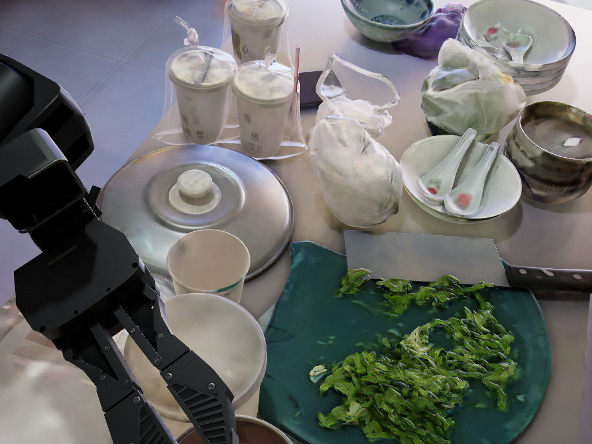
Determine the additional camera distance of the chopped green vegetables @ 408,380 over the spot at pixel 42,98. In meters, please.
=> 0.132 metres
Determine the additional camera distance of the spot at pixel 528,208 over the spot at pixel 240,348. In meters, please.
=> 0.308 metres
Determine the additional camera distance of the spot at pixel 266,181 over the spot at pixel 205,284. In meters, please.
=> 0.120 metres
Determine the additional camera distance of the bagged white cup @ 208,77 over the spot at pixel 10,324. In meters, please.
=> 0.141 metres
